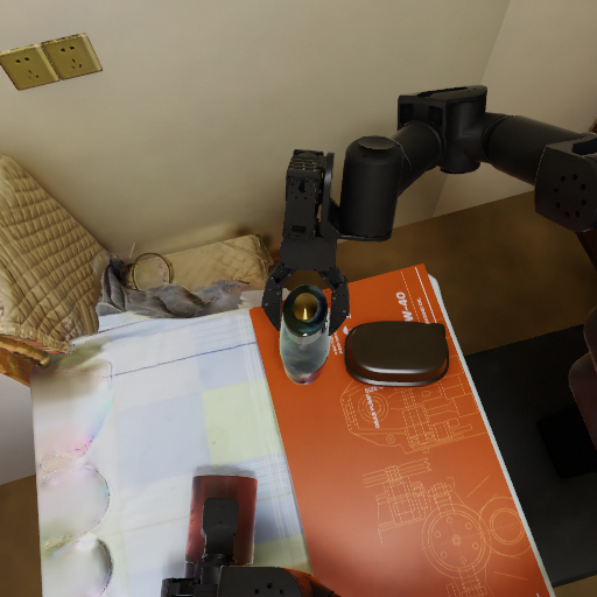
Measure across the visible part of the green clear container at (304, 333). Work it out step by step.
Real span ≈ 17.0 cm
Edge pixels: (304, 284), (304, 384)
Span in pixels = 384 − 284 = 100 px
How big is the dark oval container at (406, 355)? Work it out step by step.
Real span ≈ 19.1 cm
Edge pixels: (344, 354), (448, 354)
Span in pixels = 448 − 344 = 104 px
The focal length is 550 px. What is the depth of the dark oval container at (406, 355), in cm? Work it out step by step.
Depth = focal length × real span / span in pixels = 550 × 19.1 / 104 = 101.0 cm
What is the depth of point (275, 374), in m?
1.055
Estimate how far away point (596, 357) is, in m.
0.701
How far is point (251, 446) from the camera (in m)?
1.008
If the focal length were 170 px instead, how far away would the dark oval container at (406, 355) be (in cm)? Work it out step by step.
Depth = focal length × real span / span in pixels = 170 × 19.1 / 104 = 31.2 cm
